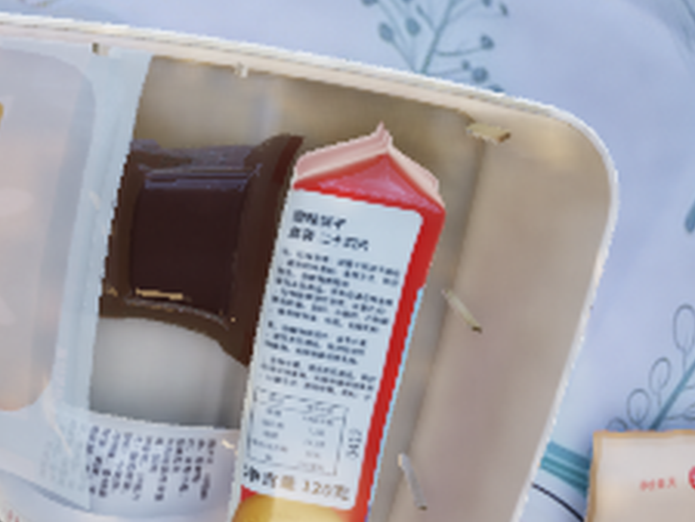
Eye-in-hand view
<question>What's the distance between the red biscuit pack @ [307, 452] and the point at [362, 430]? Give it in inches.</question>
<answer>0.6</answer>
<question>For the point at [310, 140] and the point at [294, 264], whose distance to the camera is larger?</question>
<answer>point at [310, 140]</answer>
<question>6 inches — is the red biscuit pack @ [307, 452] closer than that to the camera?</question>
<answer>no</answer>
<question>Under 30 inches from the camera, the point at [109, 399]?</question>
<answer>yes</answer>
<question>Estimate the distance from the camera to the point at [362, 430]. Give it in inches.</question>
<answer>8.3</answer>
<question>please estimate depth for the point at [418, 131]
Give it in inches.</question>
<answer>9.9</answer>
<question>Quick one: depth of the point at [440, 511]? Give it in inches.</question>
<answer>9.4</answer>
